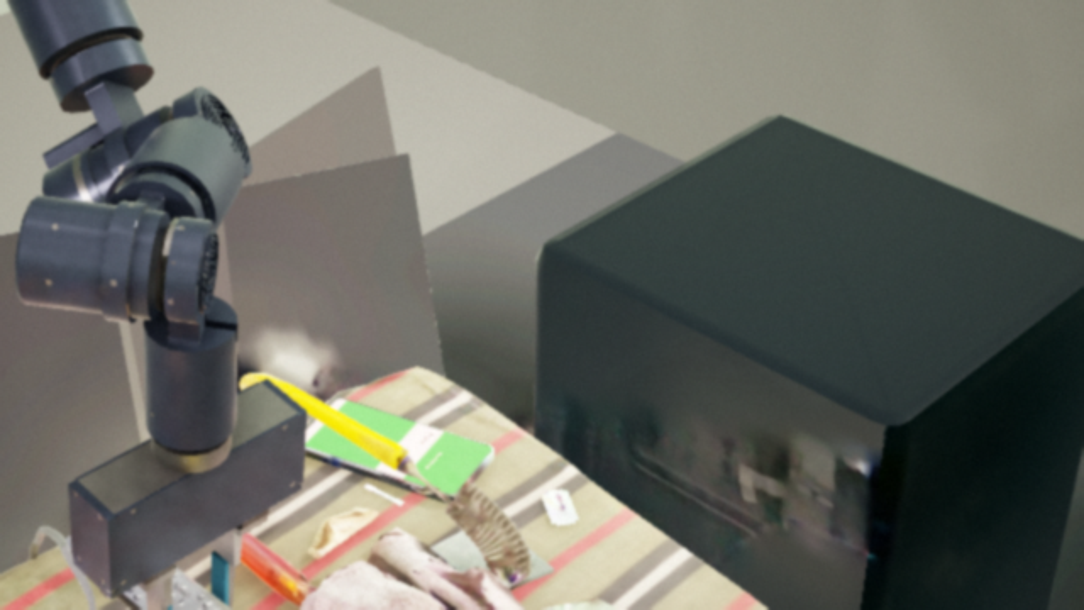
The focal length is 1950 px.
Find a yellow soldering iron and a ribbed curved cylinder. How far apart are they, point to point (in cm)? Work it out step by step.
Yellow soldering iron: at (361, 436), depth ≈ 148.5 cm
Ribbed curved cylinder: at (485, 534), depth ≈ 146.5 cm
Difference across the image ≈ 11.9 cm
Depth difference = 148.5 - 146.5 = 2.0 cm
Distance = √(difference across the image² + depth difference²) = √(11.9² + 2.0²) = 12.1 cm
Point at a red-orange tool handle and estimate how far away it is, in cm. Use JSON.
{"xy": [282, 576], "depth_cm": 146.6}
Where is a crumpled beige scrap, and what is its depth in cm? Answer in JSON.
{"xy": [329, 527], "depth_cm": 154.0}
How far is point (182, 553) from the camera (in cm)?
127.8
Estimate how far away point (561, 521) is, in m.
1.558
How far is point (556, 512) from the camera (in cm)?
156.7
